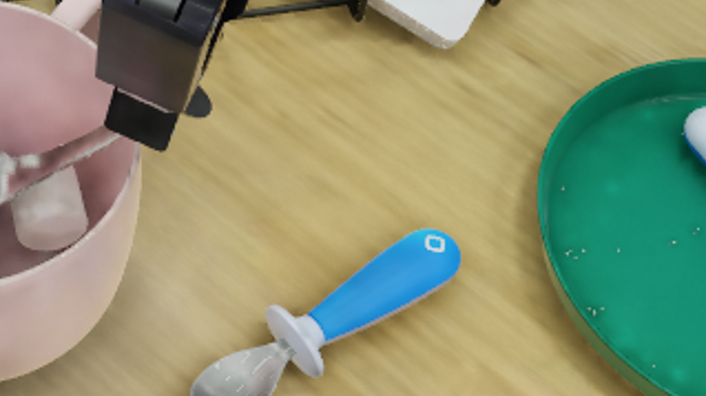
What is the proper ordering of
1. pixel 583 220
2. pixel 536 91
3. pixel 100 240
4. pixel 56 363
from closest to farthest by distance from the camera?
pixel 100 240, pixel 56 363, pixel 583 220, pixel 536 91

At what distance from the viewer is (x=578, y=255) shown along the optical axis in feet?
1.799

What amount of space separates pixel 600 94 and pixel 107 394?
0.251 m

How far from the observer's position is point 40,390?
481 millimetres

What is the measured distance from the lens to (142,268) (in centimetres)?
51.8

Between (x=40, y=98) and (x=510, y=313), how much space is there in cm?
20.4

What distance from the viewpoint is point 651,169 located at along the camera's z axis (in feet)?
1.907

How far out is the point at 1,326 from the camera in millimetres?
422

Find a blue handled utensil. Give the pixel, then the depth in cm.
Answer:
(390, 286), 50.9 cm

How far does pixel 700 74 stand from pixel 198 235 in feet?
0.783

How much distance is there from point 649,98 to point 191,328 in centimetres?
23.6

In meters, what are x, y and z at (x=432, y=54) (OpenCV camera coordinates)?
(0.036, -0.066, 0.609)

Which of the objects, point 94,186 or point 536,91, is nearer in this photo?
point 94,186

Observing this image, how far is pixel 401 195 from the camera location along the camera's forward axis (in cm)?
55.9

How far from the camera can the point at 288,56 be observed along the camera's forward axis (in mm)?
595

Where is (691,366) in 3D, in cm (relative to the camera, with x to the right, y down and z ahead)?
(13.1, 6.5, 52.5)

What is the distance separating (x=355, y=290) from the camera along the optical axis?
50.6 centimetres

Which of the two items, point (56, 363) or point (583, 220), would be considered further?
point (583, 220)
